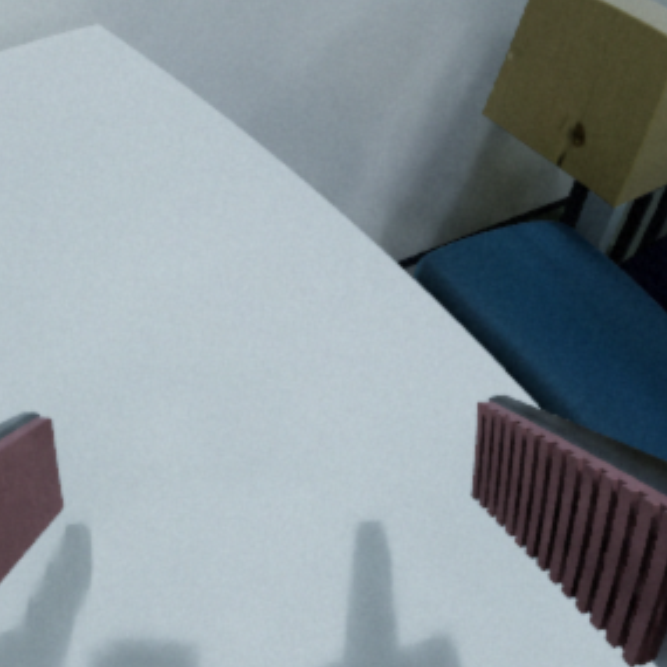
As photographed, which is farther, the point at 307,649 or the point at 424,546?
the point at 424,546

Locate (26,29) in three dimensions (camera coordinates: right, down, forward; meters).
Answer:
(-0.394, -0.420, 0.525)

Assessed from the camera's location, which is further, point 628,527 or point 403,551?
point 403,551

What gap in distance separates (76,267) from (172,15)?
2.014 ft

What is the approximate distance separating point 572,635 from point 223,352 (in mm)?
161

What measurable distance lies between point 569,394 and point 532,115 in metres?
0.49

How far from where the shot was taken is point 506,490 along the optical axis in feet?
0.28

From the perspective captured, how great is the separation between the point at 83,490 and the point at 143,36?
715 millimetres

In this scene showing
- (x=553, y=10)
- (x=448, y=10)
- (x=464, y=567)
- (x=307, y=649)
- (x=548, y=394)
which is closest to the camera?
(x=307, y=649)

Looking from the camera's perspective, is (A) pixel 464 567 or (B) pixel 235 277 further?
(B) pixel 235 277

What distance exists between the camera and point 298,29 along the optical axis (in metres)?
0.77

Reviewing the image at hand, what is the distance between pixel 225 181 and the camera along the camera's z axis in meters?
0.28

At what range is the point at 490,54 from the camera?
3.475ft

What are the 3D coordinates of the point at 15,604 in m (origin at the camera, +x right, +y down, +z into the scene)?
(-0.093, 0.084, 0.120)

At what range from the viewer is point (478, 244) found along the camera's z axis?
30.16 inches

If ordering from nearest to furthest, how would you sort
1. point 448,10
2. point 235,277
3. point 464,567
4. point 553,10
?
1. point 464,567
2. point 235,277
3. point 553,10
4. point 448,10

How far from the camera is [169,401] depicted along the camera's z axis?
178 millimetres

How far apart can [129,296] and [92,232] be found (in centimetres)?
5.8

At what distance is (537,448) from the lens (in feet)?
0.25

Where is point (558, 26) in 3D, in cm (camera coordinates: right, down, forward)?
(37.4, -47.4, 67.2)

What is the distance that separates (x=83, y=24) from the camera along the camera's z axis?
22.44 inches

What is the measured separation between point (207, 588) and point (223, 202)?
7.74 inches

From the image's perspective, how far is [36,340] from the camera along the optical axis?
0.19 metres
